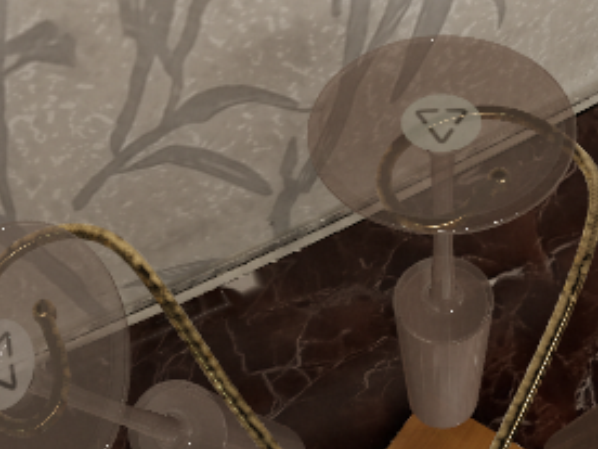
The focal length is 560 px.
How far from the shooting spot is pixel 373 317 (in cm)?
46.5

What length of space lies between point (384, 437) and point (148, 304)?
10.32 inches

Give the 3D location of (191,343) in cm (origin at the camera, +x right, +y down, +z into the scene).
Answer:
(-2.4, 2.7, 12.2)

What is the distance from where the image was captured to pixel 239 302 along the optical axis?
49.8 cm

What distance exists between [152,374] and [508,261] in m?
0.326

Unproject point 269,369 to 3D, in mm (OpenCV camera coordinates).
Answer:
(-27, 121, 461)

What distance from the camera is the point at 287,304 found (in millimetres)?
488

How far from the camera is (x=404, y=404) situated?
42.3 centimetres

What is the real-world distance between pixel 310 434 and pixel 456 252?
20.0 centimetres

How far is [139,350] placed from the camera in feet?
1.616

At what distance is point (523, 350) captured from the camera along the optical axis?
0.422 meters

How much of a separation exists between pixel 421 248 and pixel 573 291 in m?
0.378

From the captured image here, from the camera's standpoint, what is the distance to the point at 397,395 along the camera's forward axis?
16.84 inches

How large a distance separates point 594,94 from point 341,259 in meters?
0.356

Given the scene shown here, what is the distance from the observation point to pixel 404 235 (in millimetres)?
499

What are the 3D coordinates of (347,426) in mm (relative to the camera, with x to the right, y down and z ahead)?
(33, 159, 424)

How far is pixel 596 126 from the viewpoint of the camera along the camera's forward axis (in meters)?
0.513
